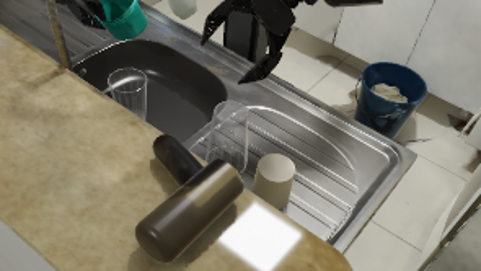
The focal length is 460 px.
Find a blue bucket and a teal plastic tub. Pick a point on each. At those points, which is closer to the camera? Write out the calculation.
Blue bucket: pixel (398, 113), depth ≈ 206.6 cm
Teal plastic tub: pixel (118, 22), depth ≈ 99.8 cm
Compare the depths: 99.8 < 206.6
Closer to the camera: teal plastic tub
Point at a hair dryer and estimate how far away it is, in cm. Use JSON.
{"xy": [206, 185], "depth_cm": 57.8}
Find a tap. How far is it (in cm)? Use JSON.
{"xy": [186, 7], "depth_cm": 67.6}
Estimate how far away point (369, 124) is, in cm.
218.0
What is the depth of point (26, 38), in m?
1.18
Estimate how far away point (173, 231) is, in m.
0.54
